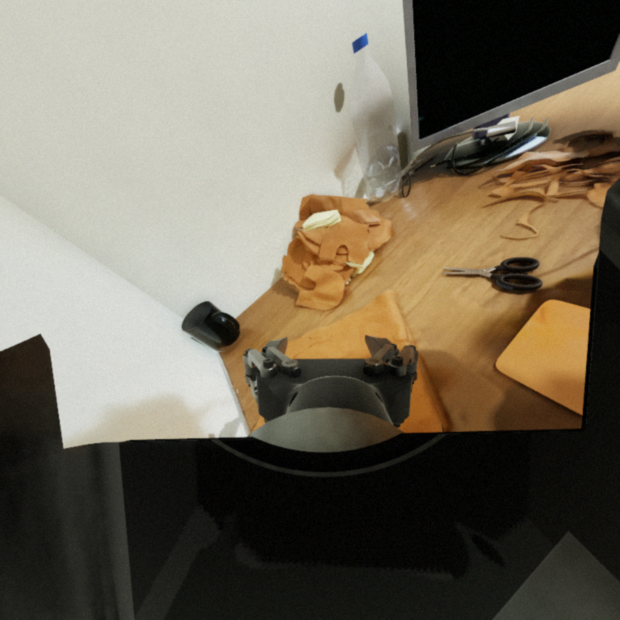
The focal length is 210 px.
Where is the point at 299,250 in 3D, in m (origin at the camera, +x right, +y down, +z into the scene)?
(-0.026, -0.155, 0.539)

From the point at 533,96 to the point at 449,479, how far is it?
2.730 feet

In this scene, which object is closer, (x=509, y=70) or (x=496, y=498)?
(x=496, y=498)

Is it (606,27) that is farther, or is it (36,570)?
(606,27)

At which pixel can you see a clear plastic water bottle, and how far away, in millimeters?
(375, 125), 483 millimeters

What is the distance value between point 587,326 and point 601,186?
0.286 metres

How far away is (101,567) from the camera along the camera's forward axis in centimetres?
1.5

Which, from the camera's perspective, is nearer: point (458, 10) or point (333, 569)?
point (333, 569)

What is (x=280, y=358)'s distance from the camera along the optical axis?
0.135 m

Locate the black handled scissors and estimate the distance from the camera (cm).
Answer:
(532, 267), 30.7 cm

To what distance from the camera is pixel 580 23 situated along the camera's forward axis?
38.8 centimetres

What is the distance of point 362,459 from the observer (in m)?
0.015

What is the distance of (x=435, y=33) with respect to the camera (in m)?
0.428

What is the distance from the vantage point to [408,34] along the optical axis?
43.3 cm

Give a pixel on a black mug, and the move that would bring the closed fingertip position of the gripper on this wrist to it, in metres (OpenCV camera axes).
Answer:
(215, 322), offset (-0.229, -0.004, 0.221)

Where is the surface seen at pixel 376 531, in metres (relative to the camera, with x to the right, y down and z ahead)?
(0.005, 0.015, 0.014)

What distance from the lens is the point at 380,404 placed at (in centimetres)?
8.7

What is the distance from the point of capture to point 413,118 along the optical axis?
1.744ft

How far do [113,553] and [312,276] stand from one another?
0.466 meters
